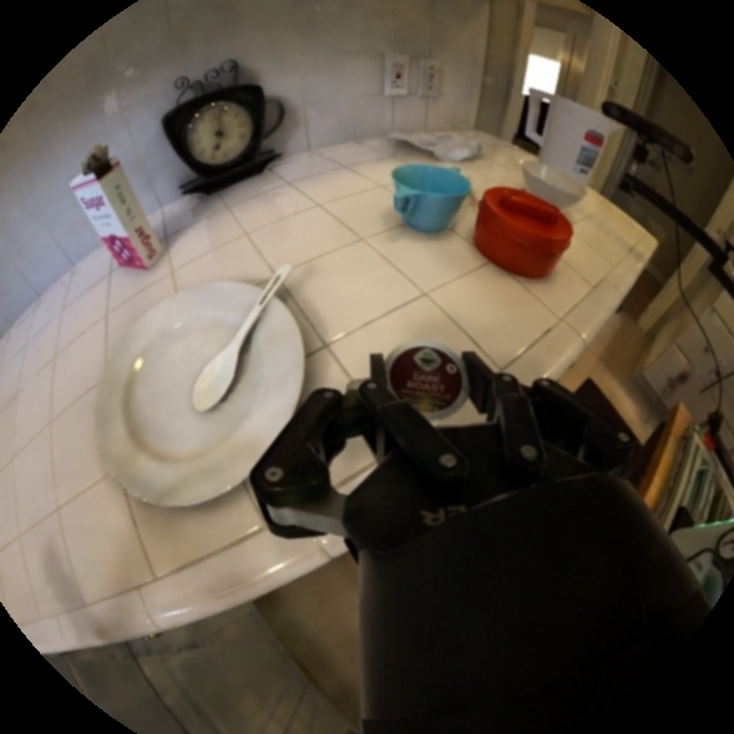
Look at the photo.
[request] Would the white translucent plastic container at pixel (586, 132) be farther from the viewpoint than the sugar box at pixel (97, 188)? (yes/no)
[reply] yes
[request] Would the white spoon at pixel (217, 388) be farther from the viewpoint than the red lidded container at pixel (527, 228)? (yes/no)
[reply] no
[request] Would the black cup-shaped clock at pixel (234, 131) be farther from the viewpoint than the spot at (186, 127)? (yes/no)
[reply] yes
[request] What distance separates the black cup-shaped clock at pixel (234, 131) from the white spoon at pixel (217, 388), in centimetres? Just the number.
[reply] 45.7
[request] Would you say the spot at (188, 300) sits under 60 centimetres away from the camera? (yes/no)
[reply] yes
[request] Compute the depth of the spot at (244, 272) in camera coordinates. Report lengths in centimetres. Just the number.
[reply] 30.1
